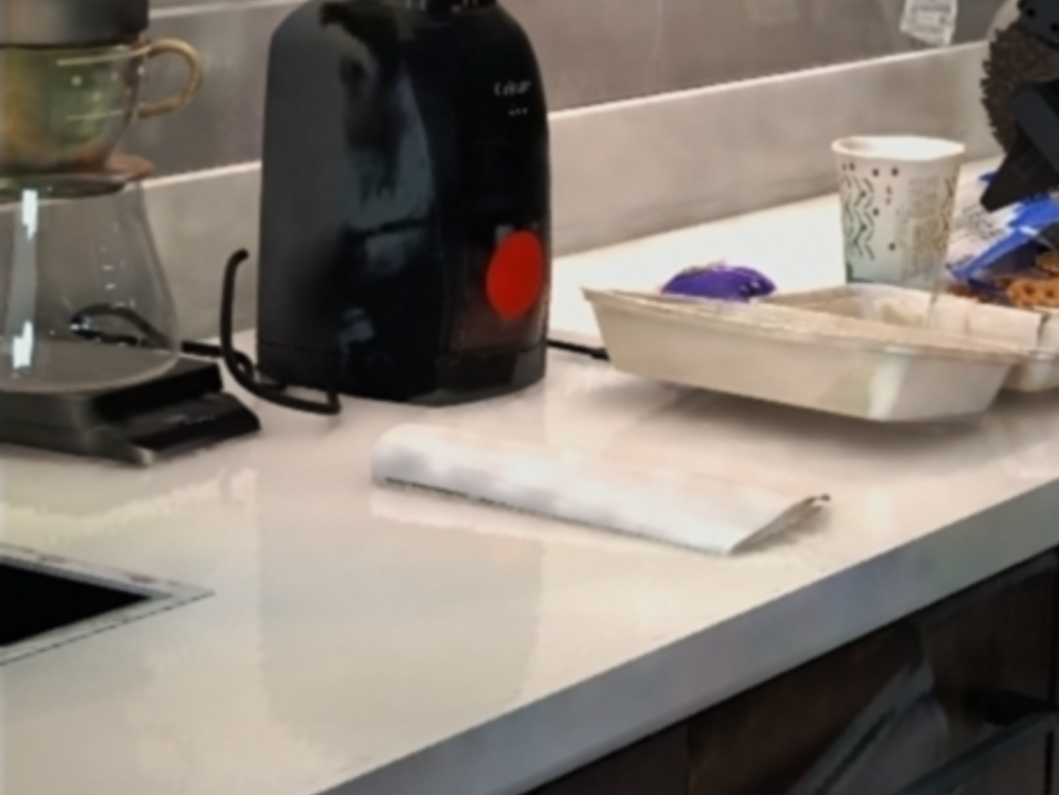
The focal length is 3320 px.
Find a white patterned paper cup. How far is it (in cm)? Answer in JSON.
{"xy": [902, 198], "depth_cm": 217.3}
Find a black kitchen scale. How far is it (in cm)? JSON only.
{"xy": [126, 416], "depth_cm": 177.9}
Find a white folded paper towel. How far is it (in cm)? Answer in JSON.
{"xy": [429, 455], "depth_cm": 171.9}
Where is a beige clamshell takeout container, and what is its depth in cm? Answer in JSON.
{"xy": [867, 374], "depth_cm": 182.3}
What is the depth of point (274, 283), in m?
1.948
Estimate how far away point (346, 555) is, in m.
1.591
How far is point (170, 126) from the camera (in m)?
2.046
